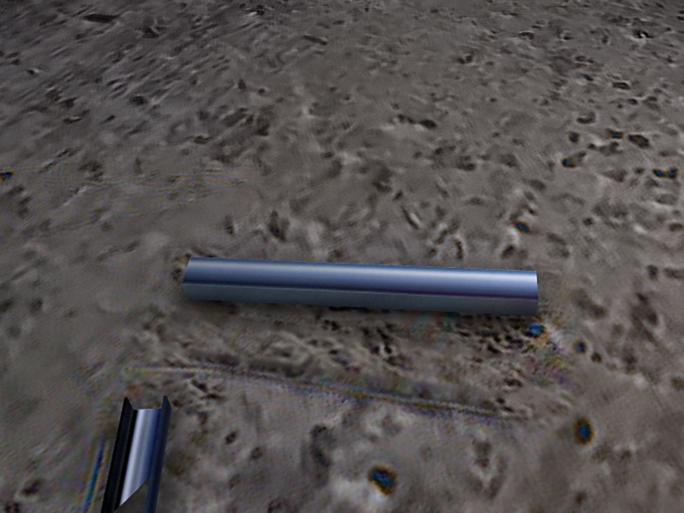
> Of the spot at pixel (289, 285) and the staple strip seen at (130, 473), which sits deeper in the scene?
My answer is the spot at pixel (289, 285).
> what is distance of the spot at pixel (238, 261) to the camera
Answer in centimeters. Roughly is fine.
That's 26 cm.
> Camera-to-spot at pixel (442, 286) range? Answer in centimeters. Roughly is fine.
It's roughly 24 cm from the lens.
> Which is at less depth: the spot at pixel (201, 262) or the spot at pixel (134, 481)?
The spot at pixel (134, 481) is nearer.
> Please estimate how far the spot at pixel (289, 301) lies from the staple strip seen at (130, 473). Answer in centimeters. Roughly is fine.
Somewhere around 7 cm.
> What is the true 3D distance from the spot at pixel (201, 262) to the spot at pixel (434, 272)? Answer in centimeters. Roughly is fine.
8 cm
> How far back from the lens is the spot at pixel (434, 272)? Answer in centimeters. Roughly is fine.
That's 25 cm.
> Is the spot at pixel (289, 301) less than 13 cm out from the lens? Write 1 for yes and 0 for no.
0
